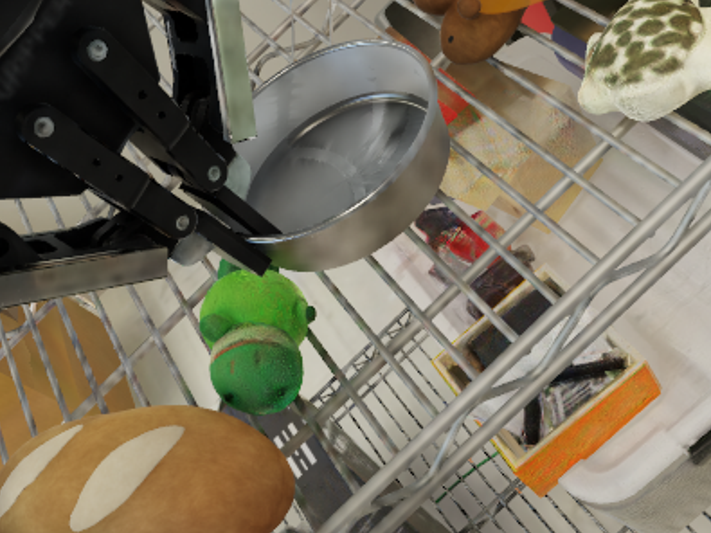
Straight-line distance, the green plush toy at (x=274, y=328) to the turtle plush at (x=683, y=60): eighteen centimetres.
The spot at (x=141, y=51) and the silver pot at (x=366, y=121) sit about twelve centimetres from each other.
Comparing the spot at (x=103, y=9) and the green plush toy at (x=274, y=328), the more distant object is the green plush toy at (x=274, y=328).
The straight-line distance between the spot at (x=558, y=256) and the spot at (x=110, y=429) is fifty-seven centimetres.
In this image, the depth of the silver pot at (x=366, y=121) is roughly thirty-five centimetres.
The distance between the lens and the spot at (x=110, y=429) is thirty-three centimetres.
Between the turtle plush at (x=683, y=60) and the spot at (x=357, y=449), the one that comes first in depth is the turtle plush at (x=683, y=60).
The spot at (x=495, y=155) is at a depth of seventy-three centimetres.
